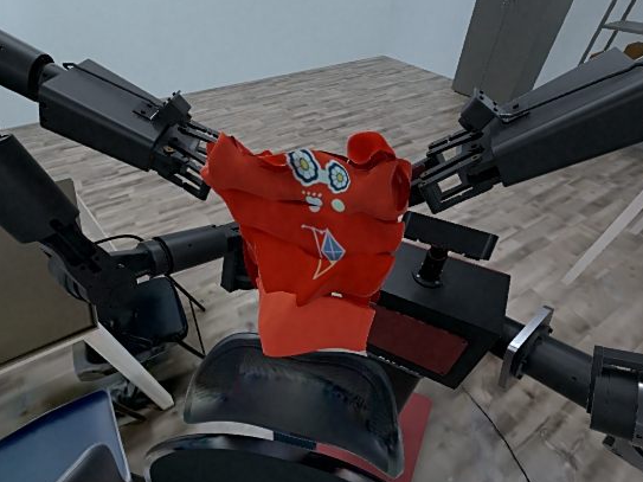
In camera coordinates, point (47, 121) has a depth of 299 mm.
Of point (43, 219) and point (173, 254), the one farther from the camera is point (173, 254).
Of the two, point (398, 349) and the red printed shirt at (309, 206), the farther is point (398, 349).
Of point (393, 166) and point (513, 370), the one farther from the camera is point (513, 370).
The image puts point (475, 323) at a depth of 557 mm.
